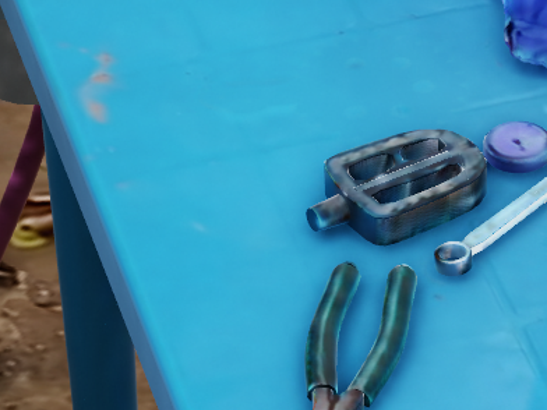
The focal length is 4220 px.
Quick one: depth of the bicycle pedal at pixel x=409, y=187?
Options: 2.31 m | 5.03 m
2.31 m
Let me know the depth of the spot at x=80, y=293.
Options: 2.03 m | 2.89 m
2.89 m
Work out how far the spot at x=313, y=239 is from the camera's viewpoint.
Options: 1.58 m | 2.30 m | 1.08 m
2.30 m
